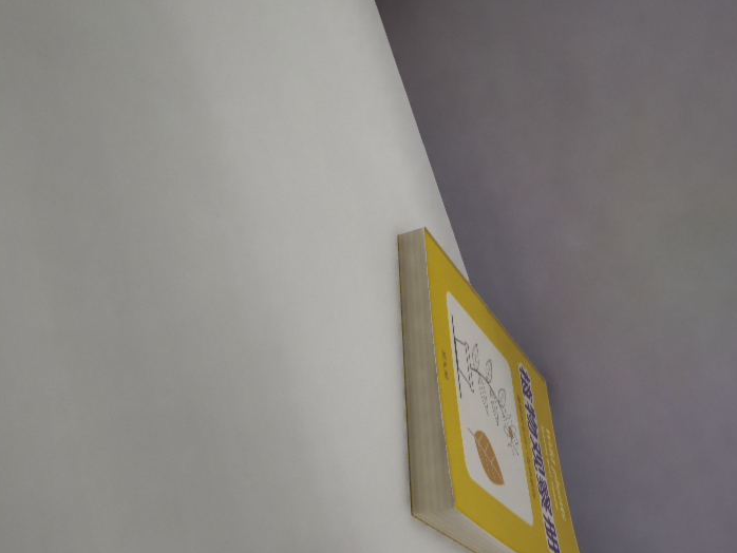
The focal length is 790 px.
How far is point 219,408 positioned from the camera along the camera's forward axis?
0.230 metres

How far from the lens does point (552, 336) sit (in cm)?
56.4

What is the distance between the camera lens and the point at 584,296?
550mm

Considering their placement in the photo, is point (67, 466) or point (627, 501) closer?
point (67, 466)

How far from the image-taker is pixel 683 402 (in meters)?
0.544

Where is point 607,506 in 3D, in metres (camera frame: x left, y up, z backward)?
(-0.174, -0.167, -0.579)

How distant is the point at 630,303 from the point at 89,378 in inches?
16.95

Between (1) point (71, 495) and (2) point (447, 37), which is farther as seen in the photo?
(2) point (447, 37)

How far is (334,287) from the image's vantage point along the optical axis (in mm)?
322

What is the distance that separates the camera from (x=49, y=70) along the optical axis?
0.203 metres

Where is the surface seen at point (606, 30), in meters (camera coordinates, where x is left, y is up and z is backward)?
(-0.153, 0.159, -0.508)

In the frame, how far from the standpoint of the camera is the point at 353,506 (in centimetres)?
28.7

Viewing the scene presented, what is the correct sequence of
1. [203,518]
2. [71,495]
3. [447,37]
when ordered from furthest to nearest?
[447,37], [203,518], [71,495]

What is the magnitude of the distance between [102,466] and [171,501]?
0.025 metres

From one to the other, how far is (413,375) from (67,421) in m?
0.205

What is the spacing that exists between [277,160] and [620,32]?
301mm

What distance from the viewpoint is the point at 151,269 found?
0.219 meters
